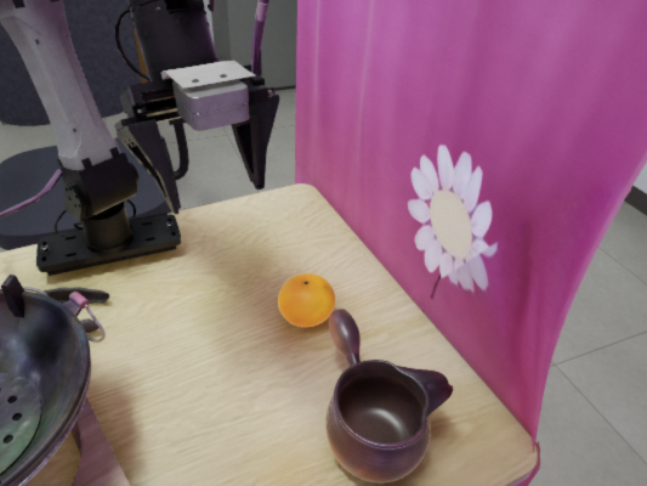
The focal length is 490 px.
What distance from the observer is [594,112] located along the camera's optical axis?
366 millimetres

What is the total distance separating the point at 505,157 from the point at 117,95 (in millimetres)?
1330

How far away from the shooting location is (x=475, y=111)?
0.486 m

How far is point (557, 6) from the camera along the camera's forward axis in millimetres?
381

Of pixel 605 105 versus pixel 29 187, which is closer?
pixel 605 105

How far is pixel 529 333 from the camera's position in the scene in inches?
18.96

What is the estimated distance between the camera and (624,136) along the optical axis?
0.345m

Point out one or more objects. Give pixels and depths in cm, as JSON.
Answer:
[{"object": "orange", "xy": [305, 308], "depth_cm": 61.7}, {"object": "brown teapot", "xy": [391, 424], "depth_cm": 54.8}]

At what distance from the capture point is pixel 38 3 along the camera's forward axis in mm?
520

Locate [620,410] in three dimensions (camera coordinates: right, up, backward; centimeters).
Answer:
(86.4, -48.5, -144.6)

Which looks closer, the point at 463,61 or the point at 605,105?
the point at 605,105

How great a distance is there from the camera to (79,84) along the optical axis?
1.871ft

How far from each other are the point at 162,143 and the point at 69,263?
0.404 metres

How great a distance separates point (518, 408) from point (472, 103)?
1.110ft

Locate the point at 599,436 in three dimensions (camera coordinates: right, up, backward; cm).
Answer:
(76.3, -53.6, -137.6)

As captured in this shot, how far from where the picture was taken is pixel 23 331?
48.1 centimetres

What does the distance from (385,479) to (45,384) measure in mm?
341

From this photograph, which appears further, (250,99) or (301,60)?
(301,60)
